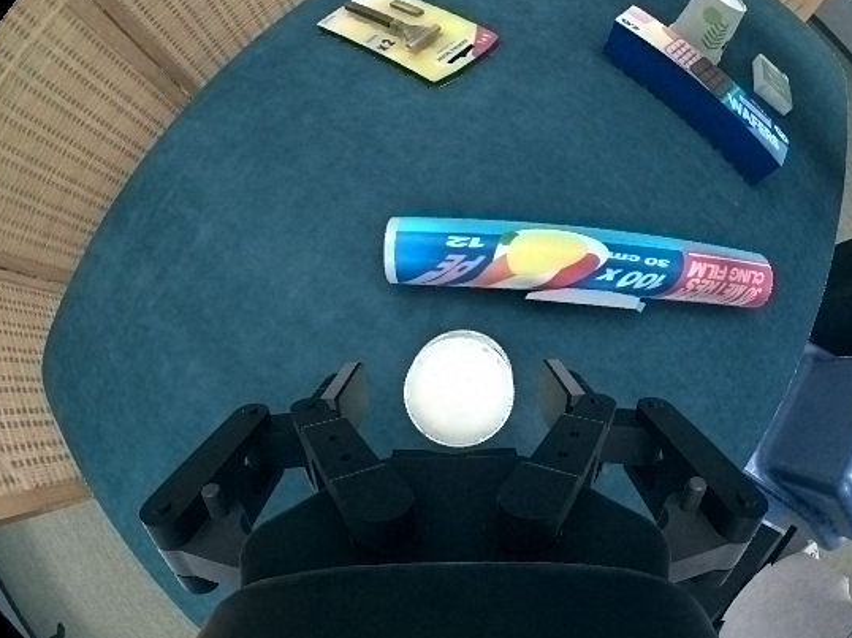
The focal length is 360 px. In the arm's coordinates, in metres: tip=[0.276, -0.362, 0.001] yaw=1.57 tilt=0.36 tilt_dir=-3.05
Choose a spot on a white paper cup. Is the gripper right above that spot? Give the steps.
White paper cup: at (471, 374)
Where the gripper would land: (453, 378)
Gap right in the image ≈ 0.008 m
Gap up in the image ≈ 0.002 m
Image right, in the arm's axes = (cos(yaw), sin(yaw)) = (cos(1.57), sin(1.57)) = (0.001, 1.000)
Image up, in the arm's axes = (-sin(yaw), cos(yaw)) = (-1.000, 0.001)
Move = gap right × image right + gap up × image up = 0.008 × (0.001, 1.000) + 0.002 × (-1.000, 0.001) = (-0.002, 0.008) m
Goal = tip + move = (0.276, -0.362) + (-0.002, 0.008) = (0.274, -0.354) m
Distance to move = √((-0.002)² + 0.008²) = 0.008 m
Lined up (within 0.02 m)? 0.008 < 0.02, so yes
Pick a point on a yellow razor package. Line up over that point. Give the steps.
Yellow razor package: at (431, 40)
Where the gripper would land: (453, 378)
Gap right in the image ≈ -0.016 m
Gap up in the image ≈ 0.311 m
Image right, in the arm's axes = (cos(yaw), sin(yaw)) = (cos(1.57), sin(1.57)) = (0.001, 1.000)
Image up, in the arm's axes = (-sin(yaw), cos(yaw)) = (-1.000, 0.001)
Move = gap right × image right + gap up × image up = -0.016 × (0.001, 1.000) + 0.311 × (-1.000, 0.001) = (-0.311, -0.016) m
Goal = tip + move = (0.276, -0.362) + (-0.311, -0.016) = (-0.035, -0.378) m
Distance to move = √((-0.311)² + (-0.016)²) = 0.311 m
Lined up before the move (within 0.02 m)? 0.311 ≥ 0.02, so no
